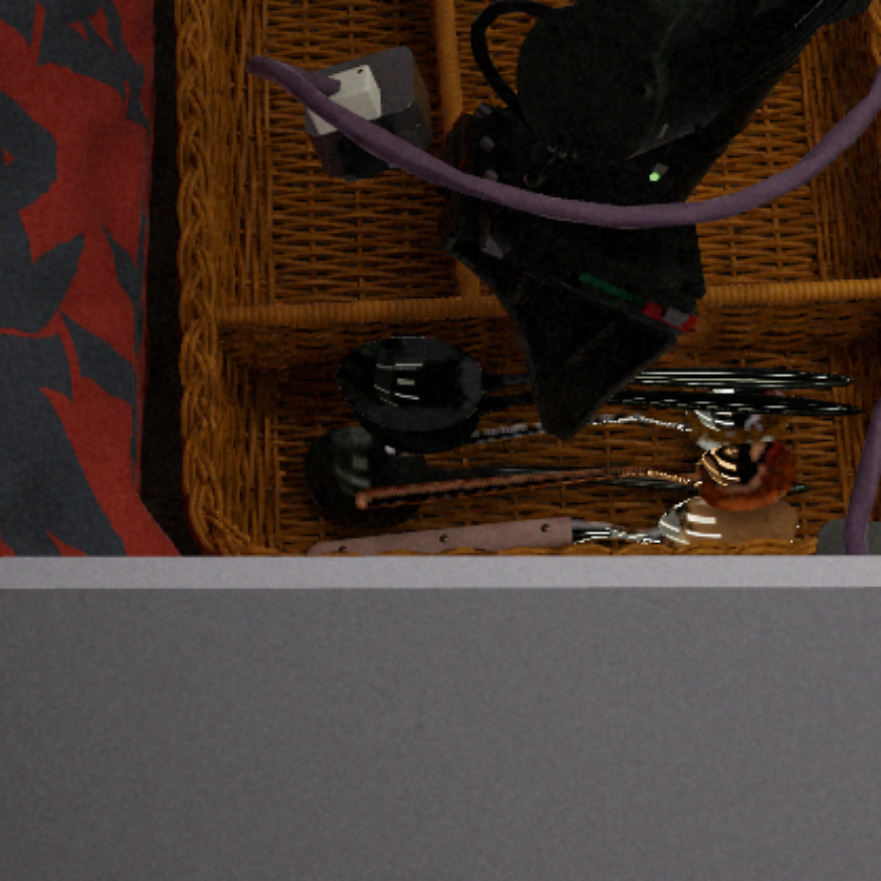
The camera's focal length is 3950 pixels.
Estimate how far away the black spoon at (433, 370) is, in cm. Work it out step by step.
Actual span ≈ 3.6 cm
Edges: (433, 339), (433, 428)
Span in pixels = 428 - 339 = 89 px
Distance = focal length * actual span / span in pixels = 3950 * 3.6 / 89 = 159.8 cm
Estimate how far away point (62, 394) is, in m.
1.407
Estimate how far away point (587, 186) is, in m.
1.444
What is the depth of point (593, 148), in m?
1.361
